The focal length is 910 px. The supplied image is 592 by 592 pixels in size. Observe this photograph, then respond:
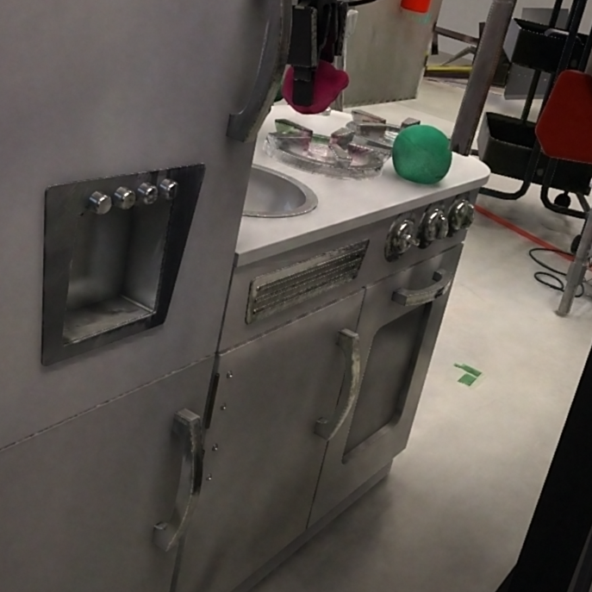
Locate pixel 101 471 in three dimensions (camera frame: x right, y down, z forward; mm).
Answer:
(-136, 122, 648)

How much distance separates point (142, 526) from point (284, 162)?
39.6 centimetres

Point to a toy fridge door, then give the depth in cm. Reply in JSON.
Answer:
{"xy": [177, 77], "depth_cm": 55.0}

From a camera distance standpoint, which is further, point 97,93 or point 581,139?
point 581,139

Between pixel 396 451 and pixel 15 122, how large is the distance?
0.838 meters

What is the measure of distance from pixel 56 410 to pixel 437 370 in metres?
1.075

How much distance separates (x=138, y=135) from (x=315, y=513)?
609 mm

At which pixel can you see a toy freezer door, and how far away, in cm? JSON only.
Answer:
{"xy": [12, 554], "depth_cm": 60.1}

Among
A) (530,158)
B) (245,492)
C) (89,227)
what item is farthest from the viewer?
(530,158)

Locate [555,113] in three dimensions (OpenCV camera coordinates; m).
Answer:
(0.175, -0.123, 0.608)

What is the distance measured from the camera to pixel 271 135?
0.940m

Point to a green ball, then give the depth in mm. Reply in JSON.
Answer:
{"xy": [420, 153], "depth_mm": 955}

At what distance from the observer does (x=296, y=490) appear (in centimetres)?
96.1

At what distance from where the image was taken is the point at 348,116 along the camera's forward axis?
1.227 meters

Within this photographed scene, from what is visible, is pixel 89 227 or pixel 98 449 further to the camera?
pixel 98 449

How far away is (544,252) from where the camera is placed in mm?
2349

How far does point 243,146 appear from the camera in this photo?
636 mm

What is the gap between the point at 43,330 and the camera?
1.765 feet

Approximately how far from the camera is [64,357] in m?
0.563

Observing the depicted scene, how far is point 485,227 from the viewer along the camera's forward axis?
244.0cm
